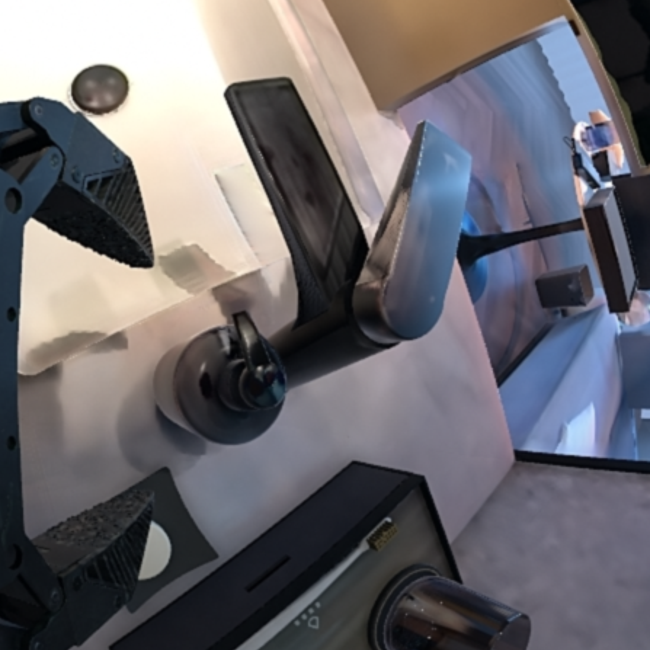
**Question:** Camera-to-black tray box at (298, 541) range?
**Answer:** 28.1 cm

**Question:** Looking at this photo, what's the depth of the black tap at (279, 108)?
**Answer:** 20.4 cm

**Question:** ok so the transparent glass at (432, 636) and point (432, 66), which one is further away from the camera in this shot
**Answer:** Point (432, 66)

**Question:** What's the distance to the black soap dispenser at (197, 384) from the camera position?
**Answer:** 21.0 cm

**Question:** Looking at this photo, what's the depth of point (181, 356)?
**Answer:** 21.7 cm

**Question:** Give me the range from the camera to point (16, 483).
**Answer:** 6.4 cm

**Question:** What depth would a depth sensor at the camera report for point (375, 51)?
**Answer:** 40.7 cm

